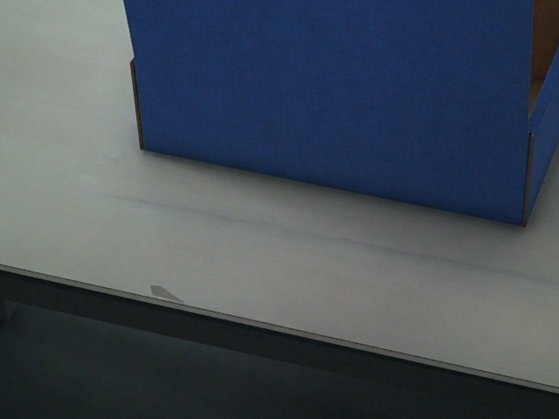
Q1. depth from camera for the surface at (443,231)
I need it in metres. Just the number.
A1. 1.17

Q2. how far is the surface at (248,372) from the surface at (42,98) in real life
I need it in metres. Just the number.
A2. 0.87

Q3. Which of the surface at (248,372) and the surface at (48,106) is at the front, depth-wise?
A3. surface at (48,106)

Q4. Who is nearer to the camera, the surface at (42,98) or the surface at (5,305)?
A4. surface at (42,98)

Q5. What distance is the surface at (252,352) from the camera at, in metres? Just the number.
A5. 1.11

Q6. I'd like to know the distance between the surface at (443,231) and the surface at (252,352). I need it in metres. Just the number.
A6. 0.17

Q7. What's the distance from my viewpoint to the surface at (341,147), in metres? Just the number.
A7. 1.18

